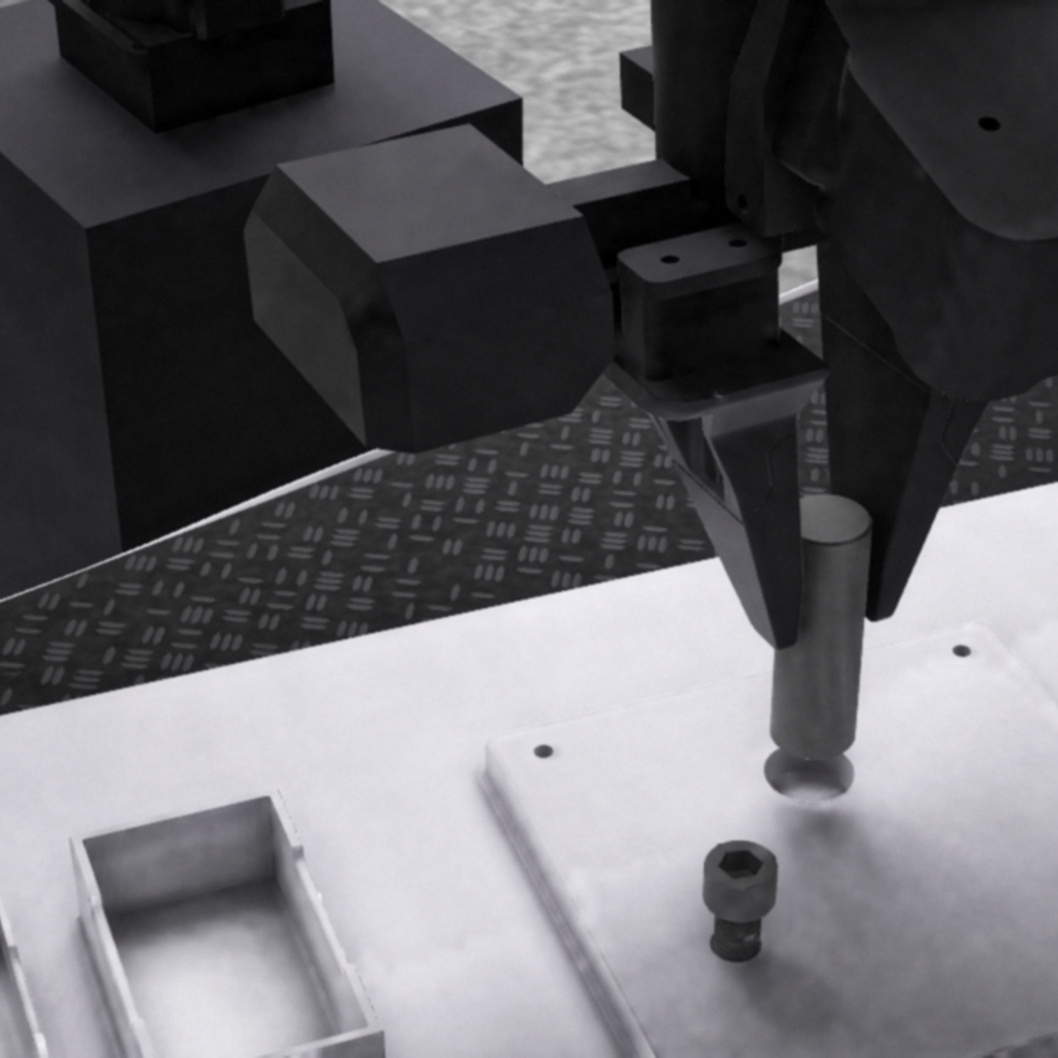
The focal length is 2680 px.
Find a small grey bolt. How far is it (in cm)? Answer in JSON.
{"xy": [728, 873], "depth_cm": 46.8}
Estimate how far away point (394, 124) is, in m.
0.765
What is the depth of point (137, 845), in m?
0.481
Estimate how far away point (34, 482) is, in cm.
81.9
